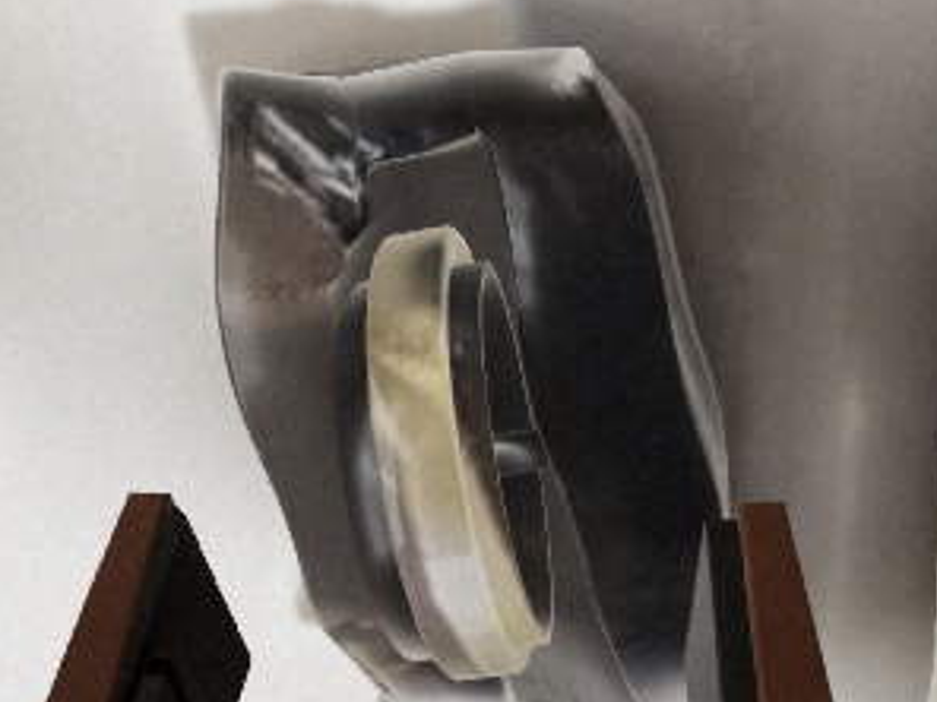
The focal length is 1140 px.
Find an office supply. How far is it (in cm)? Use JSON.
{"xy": [447, 526], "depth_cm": 17.3}
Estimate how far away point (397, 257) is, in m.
0.20
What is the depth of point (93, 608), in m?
0.09
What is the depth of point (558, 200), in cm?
19.2
